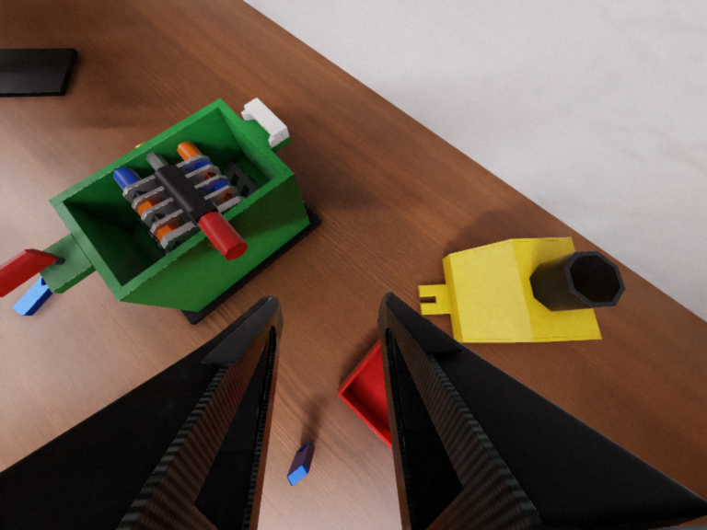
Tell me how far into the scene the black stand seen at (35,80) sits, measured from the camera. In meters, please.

Roughly 0.365m from the viewpoint.

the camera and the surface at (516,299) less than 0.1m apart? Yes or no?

no

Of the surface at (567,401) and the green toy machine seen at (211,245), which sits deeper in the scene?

The more distant is the surface at (567,401).

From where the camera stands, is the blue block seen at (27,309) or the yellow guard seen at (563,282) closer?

The yellow guard.

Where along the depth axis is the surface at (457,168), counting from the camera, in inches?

Around 14.1in.

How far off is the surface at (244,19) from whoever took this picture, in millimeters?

Maybe 426mm.

